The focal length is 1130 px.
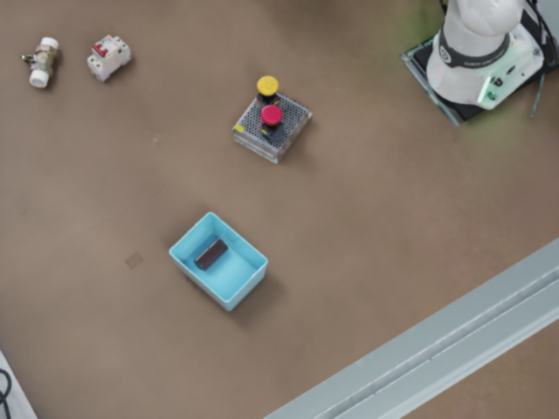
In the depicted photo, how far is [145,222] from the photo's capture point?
2070mm

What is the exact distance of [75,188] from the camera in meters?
2.100

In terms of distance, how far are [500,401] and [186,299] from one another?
0.571 meters

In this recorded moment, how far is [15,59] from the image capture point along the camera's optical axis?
222.0 centimetres

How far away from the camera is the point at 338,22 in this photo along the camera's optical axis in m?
2.245

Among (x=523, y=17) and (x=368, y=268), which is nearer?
(x=368, y=268)

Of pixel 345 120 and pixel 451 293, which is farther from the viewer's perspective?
pixel 345 120

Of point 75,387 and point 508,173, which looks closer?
point 75,387

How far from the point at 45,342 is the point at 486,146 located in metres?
0.883

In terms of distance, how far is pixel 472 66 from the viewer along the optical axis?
204.1 cm

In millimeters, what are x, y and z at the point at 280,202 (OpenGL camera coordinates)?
(2, 12, -2082)

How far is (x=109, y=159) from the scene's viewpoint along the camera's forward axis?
2125 mm

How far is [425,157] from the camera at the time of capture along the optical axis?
211.6 centimetres

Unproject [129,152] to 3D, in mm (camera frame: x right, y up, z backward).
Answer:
(-282, 108, -2131)

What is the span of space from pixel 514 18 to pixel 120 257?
2.634ft

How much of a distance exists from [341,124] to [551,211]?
42.0 centimetres

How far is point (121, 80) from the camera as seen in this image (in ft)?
7.206
